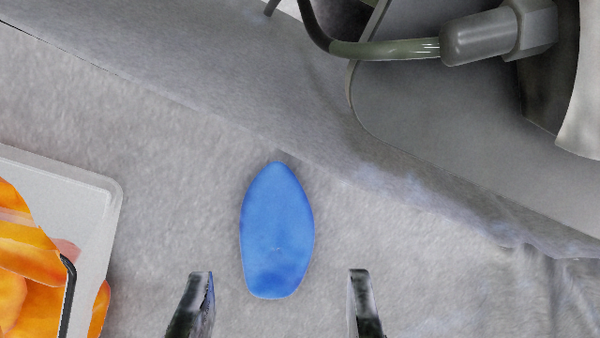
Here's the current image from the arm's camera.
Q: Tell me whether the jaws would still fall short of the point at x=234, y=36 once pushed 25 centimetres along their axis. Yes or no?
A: no
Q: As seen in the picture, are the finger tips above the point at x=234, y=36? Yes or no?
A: no
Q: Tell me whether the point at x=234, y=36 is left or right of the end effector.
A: left
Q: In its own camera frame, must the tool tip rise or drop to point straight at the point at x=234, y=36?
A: up
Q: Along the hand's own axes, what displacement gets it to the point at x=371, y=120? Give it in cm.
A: right: 3.5, then up: 5.0, then forward: 3.8
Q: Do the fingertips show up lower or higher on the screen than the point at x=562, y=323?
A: higher
